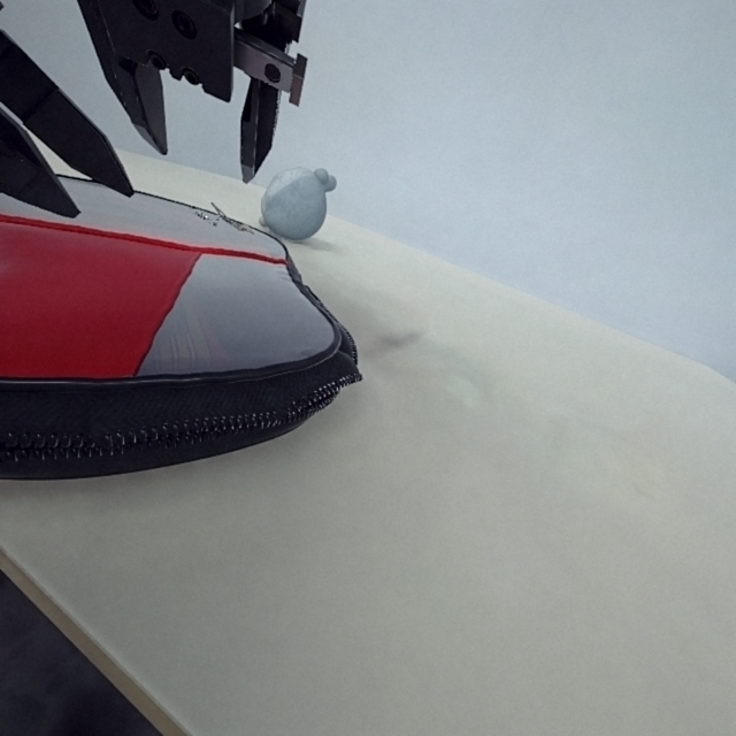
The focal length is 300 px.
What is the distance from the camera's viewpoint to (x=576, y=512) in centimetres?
11.6

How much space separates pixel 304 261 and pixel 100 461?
0.904ft

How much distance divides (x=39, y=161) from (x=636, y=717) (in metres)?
0.256

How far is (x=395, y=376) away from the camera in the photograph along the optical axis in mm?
162

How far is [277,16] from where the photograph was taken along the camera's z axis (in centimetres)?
12.0

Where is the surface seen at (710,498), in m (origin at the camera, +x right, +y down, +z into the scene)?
(0.178, 0.068, 0.158)

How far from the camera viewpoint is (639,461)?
0.551ft

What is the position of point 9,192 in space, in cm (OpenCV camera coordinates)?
(-14.7, -7.2, 12.5)

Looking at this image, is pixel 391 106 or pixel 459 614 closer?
pixel 459 614

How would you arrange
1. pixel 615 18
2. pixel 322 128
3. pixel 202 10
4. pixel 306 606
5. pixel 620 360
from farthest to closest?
pixel 322 128 → pixel 615 18 → pixel 620 360 → pixel 202 10 → pixel 306 606

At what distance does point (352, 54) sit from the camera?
0.689 meters

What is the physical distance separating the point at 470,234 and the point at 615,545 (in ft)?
2.412

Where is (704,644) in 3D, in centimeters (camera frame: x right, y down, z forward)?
(9.5, 7.8, 8.6)

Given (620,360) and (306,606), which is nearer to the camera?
(306,606)

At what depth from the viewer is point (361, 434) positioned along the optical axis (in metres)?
0.115

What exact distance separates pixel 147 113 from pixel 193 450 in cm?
16.5

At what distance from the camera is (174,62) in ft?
0.345

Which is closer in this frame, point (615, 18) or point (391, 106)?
point (615, 18)

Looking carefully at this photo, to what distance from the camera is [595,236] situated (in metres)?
0.629

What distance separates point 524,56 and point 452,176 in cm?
22.2

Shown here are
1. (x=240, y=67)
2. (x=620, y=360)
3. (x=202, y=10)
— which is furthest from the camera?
(x=620, y=360)

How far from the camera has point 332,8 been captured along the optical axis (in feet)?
2.212

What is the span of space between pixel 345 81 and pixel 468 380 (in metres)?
0.867
